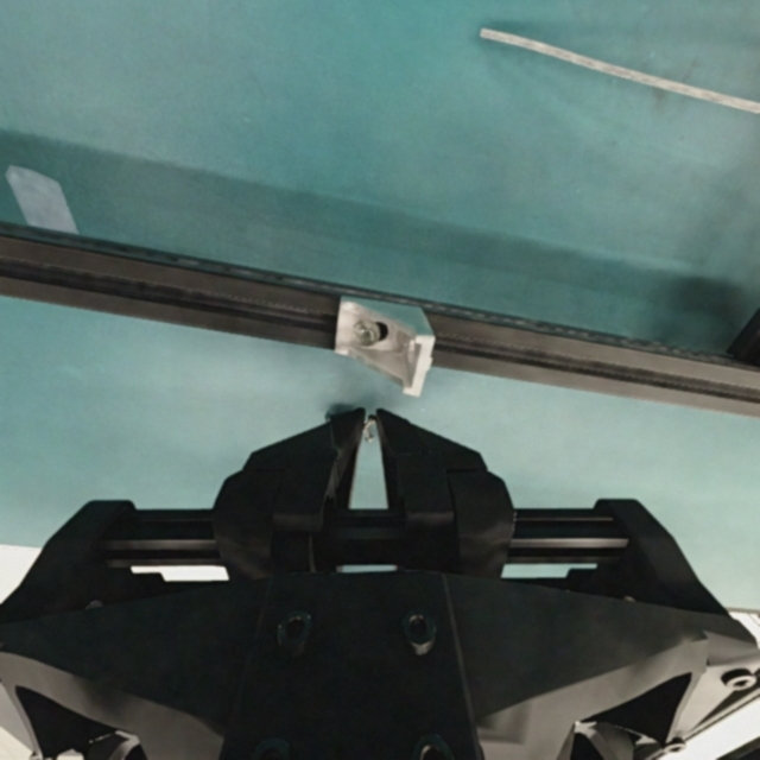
the white wire at (x=492, y=33) forward separation from the gripper tips along the gripper's axis: 5 mm.
Aim at the white wire at (x=492, y=33) image vertical direction: Up.
TCP lateral offset to the white wire at (x=492, y=33): Right by 40 mm.
